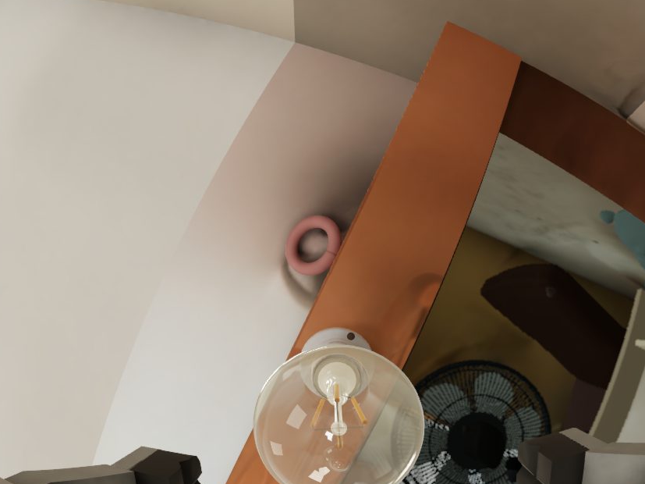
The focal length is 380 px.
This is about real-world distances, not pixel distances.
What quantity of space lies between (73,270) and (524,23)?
0.55 meters

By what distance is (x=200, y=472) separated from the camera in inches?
3.12

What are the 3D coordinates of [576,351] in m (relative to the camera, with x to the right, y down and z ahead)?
(0.206, 0.096, 0.258)

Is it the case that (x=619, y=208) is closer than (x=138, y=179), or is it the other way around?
(x=619, y=208)

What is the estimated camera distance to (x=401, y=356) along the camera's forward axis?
26.2cm

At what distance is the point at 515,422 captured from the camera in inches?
9.96

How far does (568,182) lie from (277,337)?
1.015 ft

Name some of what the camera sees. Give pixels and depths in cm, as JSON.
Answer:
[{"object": "clear glass filament bulb", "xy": [341, 431], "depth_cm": 10.6}, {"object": "pink ring", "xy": [293, 250], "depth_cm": 36.9}]

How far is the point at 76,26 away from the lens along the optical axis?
1.534 ft

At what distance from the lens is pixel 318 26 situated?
375 millimetres

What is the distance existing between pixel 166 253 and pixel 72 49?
387 mm

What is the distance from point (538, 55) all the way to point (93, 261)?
52.5 cm

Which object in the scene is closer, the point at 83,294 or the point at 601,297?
the point at 601,297

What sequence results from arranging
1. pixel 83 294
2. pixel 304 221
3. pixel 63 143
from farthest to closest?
pixel 63 143 > pixel 83 294 > pixel 304 221

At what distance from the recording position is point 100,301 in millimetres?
398

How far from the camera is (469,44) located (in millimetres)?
290

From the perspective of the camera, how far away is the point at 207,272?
0.39m

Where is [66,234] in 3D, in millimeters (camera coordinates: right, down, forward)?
(-327, -2, 415)
